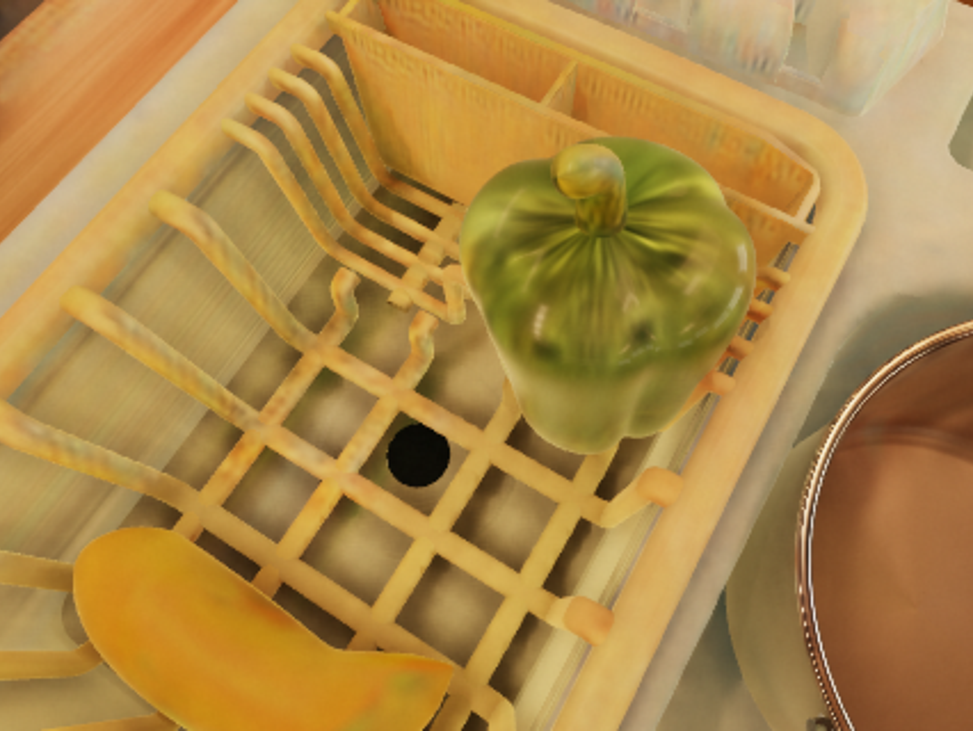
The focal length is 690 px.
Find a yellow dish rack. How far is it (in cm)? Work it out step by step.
Position in the image: (560, 74)
Endpoints: (128, 182), (737, 479)
Size in the image = sqrt((737 - 128)^2 + (479 - 182)^2) = 678 px
Physical size ≈ 13.0 cm
Distance from the camera = focal length * physical size / size in the image = 690 * 13.0 / 678 = 13.2 cm
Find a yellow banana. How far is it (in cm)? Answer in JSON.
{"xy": [222, 675], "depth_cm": 12.9}
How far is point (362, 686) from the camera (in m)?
0.13
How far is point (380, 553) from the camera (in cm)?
17.1
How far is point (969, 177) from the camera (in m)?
0.14
